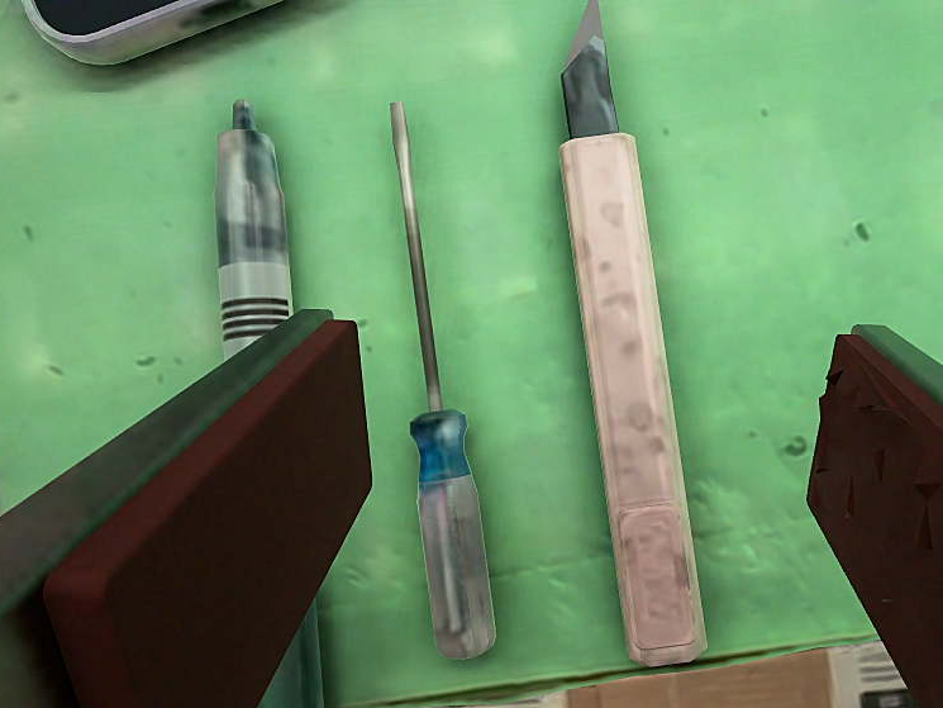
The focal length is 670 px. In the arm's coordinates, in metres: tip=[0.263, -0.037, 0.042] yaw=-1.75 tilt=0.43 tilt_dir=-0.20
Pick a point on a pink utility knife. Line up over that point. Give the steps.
Pink utility knife: pixel (647, 470)
Going straight down, the gripper lands at: (574, 402)
Offset right in the picture: about 0.016 m
Offset up in the picture: about -0.013 m
Picture right, in the arm's axes = (cos(yaw), sin(yaw)) = (cos(-1.75), sin(-1.75)) = (-0.178, -0.984)
Picture up, in the arm's axes = (-sin(yaw), cos(yaw)) = (0.984, -0.178)
Move = offset right * picture right + offset up * picture up = 0.016 * (-0.178, -0.984) + (-0.013) * (0.984, -0.178) = (-0.016, -0.013) m
New position = tip + move = (0.263, -0.037) + (-0.016, -0.013) = (0.247, -0.050) m
Distance to move = sqrt((-0.016)^2 + (-0.013)^2) = 0.021 m
Lined up already (within 0.02 m)? 0.021 >= 0.02, so no
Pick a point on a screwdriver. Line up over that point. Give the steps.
Screwdriver: pixel (448, 505)
Going straight down, the gripper lands at: (574, 402)
Offset right in the picture: about -0.026 m
Offset up in the picture: about -0.022 m
Picture right, in the arm's axes = (cos(yaw), sin(yaw)) = (cos(-1.75), sin(-1.75)) = (-0.178, -0.984)
Picture up, in the arm's axes = (-sin(yaw), cos(yaw)) = (0.984, -0.178)
Move = offset right * picture right + offset up * picture up = -0.026 * (-0.178, -0.984) + (-0.022) * (0.984, -0.178) = (-0.017, 0.029) m
New position = tip + move = (0.263, -0.037) + (-0.017, 0.029) = (0.246, -0.008) m
Distance to move = sqrt((-0.017)^2 + 0.029^2) = 0.034 m
Lined up already (within 0.02 m)? 0.034 >= 0.02, so no
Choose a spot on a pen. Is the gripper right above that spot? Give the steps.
Pen: pixel (253, 257)
Going straight down, the gripper lands at: (574, 402)
Offset right in the picture: about -0.069 m
Offset up in the picture: about 0.028 m
Picture right, in the arm's axes = (cos(yaw), sin(yaw)) = (cos(-1.75), sin(-1.75)) = (-0.178, -0.984)
Picture up, in the arm's axes = (-sin(yaw), cos(yaw)) = (0.984, -0.178)
Move = offset right * picture right + offset up * picture up = -0.069 * (-0.178, -0.984) + 0.028 * (0.984, -0.178) = (0.040, 0.063) m
New position = tip + move = (0.263, -0.037) + (0.040, 0.063) = (0.303, 0.026) m
Distance to move = sqrt(0.040^2 + 0.063^2) = 0.075 m
Lined up (within 0.02 m)? 0.075 >= 0.02, so no
